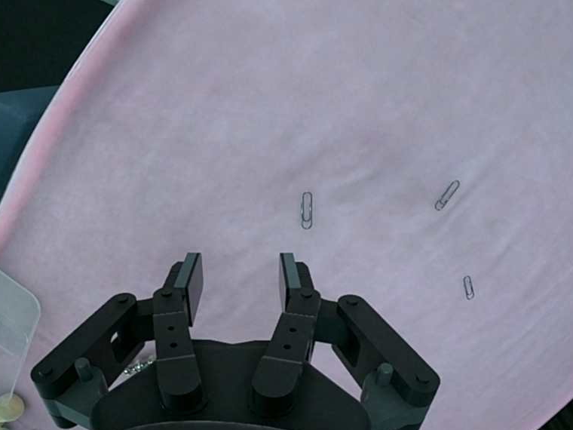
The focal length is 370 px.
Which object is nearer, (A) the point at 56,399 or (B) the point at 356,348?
(A) the point at 56,399

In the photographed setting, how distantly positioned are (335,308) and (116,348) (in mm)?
94

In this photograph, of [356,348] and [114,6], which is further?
[114,6]

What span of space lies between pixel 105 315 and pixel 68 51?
41.9 centimetres

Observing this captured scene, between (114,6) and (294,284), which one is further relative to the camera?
(114,6)

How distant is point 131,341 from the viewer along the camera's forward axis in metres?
0.139

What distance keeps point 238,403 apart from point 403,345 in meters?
0.061

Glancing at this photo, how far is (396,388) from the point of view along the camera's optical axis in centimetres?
10.8

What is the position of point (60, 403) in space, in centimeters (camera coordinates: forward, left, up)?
(9.1, 7.1, -6.1)

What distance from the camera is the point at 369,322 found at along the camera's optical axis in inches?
5.20

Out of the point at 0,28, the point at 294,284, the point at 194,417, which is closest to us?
the point at 194,417

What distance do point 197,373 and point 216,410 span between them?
0.040 ft

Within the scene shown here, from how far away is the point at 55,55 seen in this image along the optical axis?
36.1 centimetres

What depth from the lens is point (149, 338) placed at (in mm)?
142

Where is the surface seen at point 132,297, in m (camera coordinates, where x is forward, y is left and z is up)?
(0.140, 0.063, -0.034)

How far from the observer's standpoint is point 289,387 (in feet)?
0.302

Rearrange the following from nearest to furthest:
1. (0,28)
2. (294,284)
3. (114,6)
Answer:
(294,284) → (0,28) → (114,6)

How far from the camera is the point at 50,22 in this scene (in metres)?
0.296

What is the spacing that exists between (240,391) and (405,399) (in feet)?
0.171

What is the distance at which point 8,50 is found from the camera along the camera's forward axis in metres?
0.262

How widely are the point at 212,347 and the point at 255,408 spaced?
0.031 m

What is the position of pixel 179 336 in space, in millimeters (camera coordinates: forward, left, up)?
(113, 35, -40)

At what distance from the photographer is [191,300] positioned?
0.160 meters
